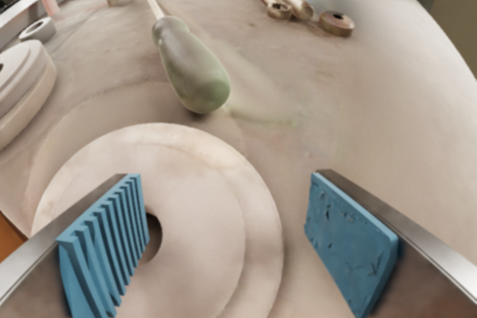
Q1. Tell me if the tool tip is pointed at point (167, 49) with no more than 3 cm of miss.
(A) Yes (B) No
A1. B

Q2. In this wrist-cam shot, is the small metal disc near (327, 21) on the left or the right side of the fingers?
(A) left (B) right
A2. B

Q3. What left-right shift would put the TCP in line with the green handled screwdriver?
(A) left: 2.2 cm (B) right: 2.2 cm
A3. A

Q4. Could you work out the full three-part move from my fingertips to the round metal bar near (300, 3)?
(A) left: 6.7 cm; up: 12.1 cm; forward: 11.9 cm (B) right: 6.7 cm; up: 12.1 cm; forward: 11.9 cm (C) right: 6.7 cm; down: 12.1 cm; forward: 11.9 cm (D) left: 6.7 cm; down: 12.1 cm; forward: 11.9 cm
A4. B

Q5. How far ahead, along the approach direction, is the green handled screwdriver from the gripper fingers?
(A) 2.7 cm (B) 4.6 cm
A5. B

